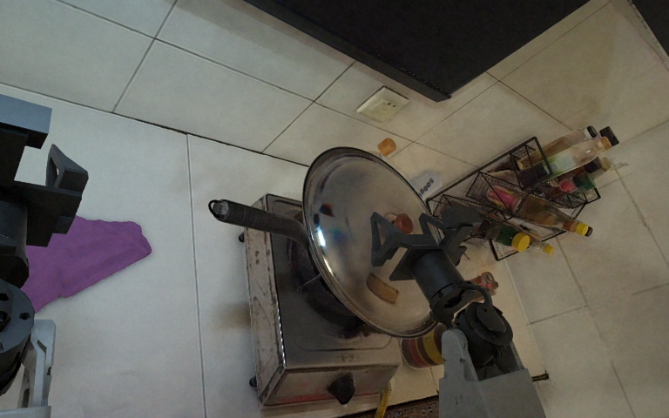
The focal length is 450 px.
For the black wok at (228, 212) versus the wall socket at (391, 99), the deeper object is the wall socket.
For the black rectangular box at (369, 57) versus the black wire spice rack at (511, 167), the deeper object is the black wire spice rack.
For the point at (590, 143) versus the steel gas stove at (347, 367), the deeper object is the point at (590, 143).
For the point at (476, 318) versus the point at (7, 124), the deeper object is the point at (476, 318).
For the point at (514, 387) versus the point at (537, 189), the deeper object is the point at (537, 189).
For the point at (361, 7) versus the point at (459, 323), the deeper object is the point at (361, 7).
The estimated distance from the steel gas stove at (347, 367) to the black rectangular box at (369, 57) is 53.4cm.
